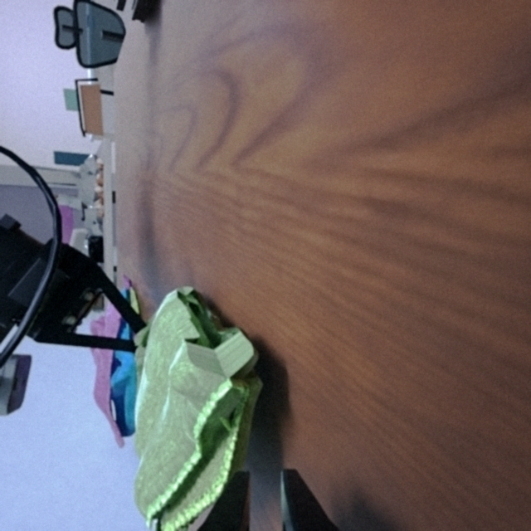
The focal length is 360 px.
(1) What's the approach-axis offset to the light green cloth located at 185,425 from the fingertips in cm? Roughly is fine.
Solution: roughly 5 centimeters
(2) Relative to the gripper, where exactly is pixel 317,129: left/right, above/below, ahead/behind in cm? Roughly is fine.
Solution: right by 2 centimeters; up by 13 centimeters; forward by 6 centimeters
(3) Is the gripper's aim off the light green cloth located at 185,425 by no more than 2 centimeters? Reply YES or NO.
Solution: NO
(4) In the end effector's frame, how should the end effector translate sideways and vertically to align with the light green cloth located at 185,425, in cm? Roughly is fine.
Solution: left by 4 centimeters; down by 1 centimeter
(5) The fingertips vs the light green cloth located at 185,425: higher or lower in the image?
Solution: lower
